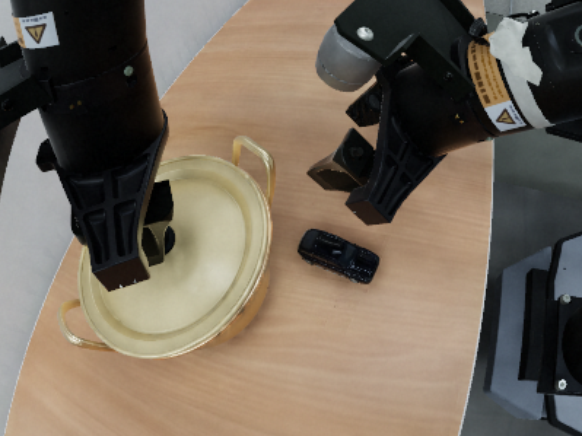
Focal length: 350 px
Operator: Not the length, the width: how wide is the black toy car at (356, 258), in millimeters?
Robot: Approximately 29 millimetres
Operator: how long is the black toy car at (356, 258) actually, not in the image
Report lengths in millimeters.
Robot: Approximately 67 millimetres
